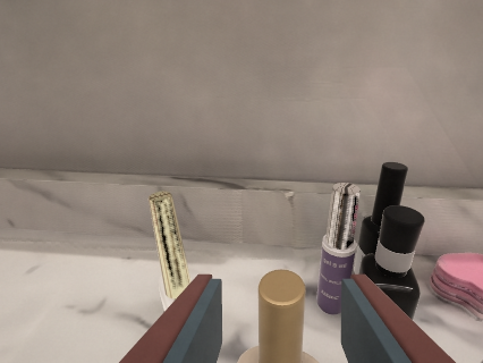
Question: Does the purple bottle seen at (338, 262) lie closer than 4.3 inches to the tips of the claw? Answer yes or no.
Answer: yes

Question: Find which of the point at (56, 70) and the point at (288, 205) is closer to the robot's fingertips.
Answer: the point at (288, 205)

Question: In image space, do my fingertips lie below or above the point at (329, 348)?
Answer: above

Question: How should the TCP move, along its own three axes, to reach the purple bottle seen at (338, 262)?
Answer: 1.4 inches right / 0.5 inches down / 3.0 inches forward

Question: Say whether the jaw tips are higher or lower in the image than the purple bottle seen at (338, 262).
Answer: lower

